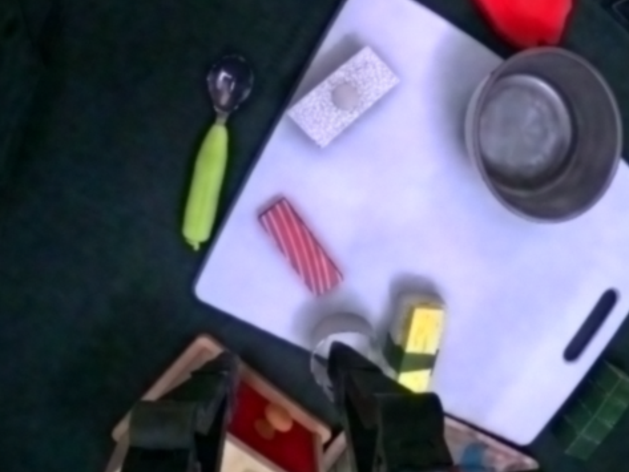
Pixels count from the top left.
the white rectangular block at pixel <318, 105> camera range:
31.4 cm
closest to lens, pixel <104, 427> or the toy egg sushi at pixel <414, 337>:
the toy egg sushi at pixel <414, 337>
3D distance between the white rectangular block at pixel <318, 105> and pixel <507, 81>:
14.6 cm
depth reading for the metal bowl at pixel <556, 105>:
34.1 cm
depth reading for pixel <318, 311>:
37.7 cm
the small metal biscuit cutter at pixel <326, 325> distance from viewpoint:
36.3 cm
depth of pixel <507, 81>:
33.5 cm
